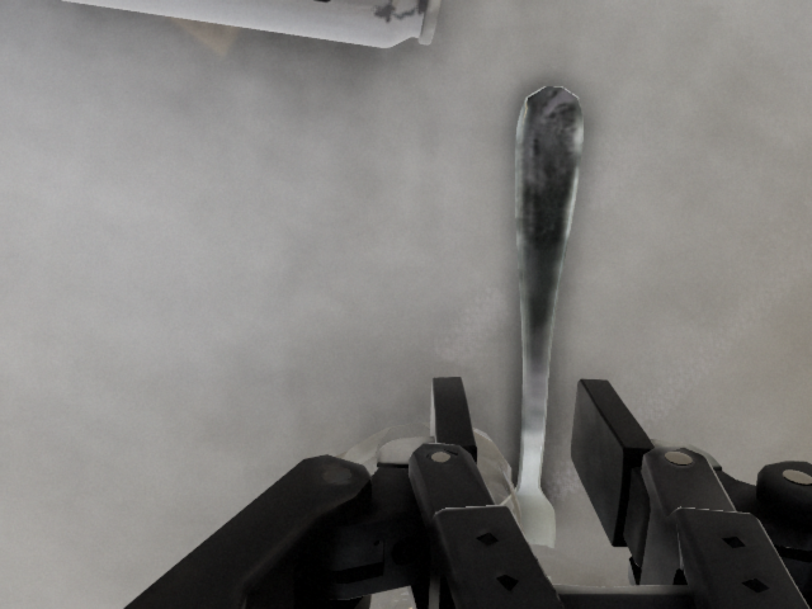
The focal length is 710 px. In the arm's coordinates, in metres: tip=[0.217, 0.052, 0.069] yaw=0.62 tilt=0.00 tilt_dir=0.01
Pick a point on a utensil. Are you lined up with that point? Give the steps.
Utensil: pixel (547, 161)
Going straight down, the gripper lands at: (494, 349)
Offset right in the image: about 0.011 m
Offset up in the image: about 0.056 m
Image right, in the arm's axes = (cos(yaw), sin(yaw)) = (cos(0.62), sin(0.62)) = (0.814, 0.581)
Image up, in the arm's axes = (-sin(yaw), cos(yaw)) = (-0.581, 0.814)
Move = offset right * image right + offset up * image up = 0.011 * (0.814, 0.581) + 0.056 * (-0.581, 0.814) = (-0.024, 0.052) m
Goal = tip + move = (0.217, 0.052) + (-0.024, 0.052) = (0.193, 0.104) m
Distance to move = sqrt((-0.024)^2 + 0.052^2) = 0.057 m
Lined up (within 0.02 m)? 0.057 >= 0.02, so no
